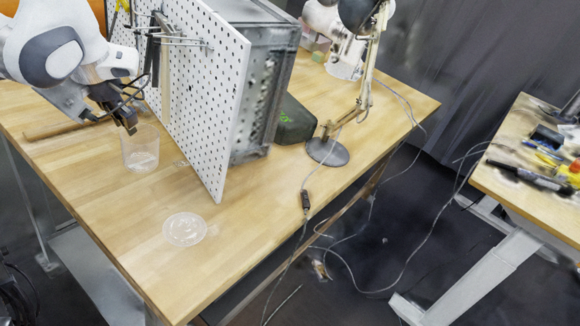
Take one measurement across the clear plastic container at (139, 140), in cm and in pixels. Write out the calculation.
Physical span: about 12.6 cm
Endpoints: (139, 122), (139, 173)
Span in pixels = 173 - 122 = 51 px
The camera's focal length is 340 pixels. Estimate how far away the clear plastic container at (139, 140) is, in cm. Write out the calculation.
Distance from the camera = focal length * physical span / span in pixels = 340 * 12.6 / 51 = 84.0 cm
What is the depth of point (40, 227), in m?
1.21
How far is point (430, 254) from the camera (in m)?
1.89
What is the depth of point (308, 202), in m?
0.88
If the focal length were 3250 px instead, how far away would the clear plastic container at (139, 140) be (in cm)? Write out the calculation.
Distance from the camera = focal length * physical span / span in pixels = 3250 * 12.6 / 51 = 802.9 cm
